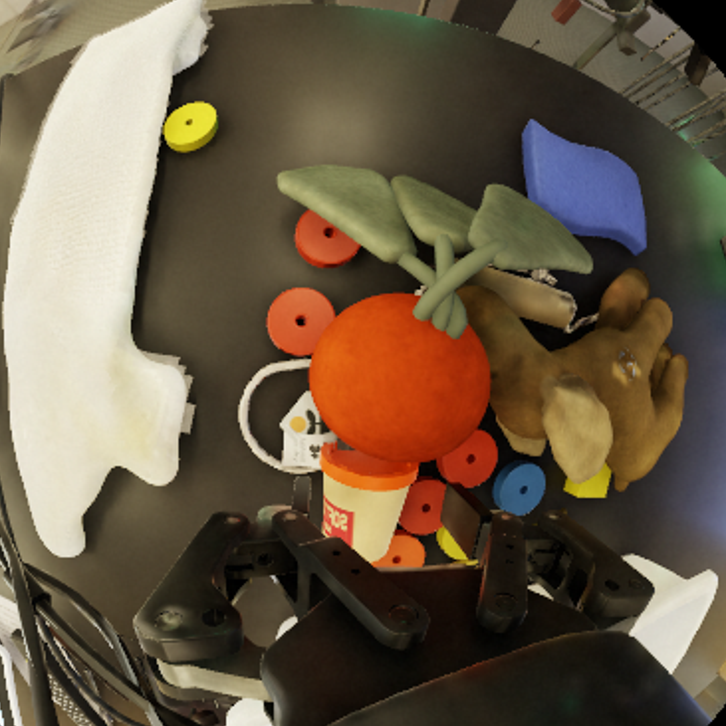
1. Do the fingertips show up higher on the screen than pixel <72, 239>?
No.
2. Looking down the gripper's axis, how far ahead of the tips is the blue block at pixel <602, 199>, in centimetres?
2.4 cm from the fingertips.
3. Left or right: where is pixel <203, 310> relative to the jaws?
Left, as far as I can tell.
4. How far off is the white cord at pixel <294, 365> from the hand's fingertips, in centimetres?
7.8 cm from the fingertips.
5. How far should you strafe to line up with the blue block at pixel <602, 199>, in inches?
That's 6.6 in right.
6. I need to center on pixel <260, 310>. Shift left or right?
The answer is left.
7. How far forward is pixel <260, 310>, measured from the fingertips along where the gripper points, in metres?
0.037 m from the fingertips.
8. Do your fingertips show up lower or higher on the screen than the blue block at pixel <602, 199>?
In the camera image, the fingertips appear lower than the blue block at pixel <602, 199>.
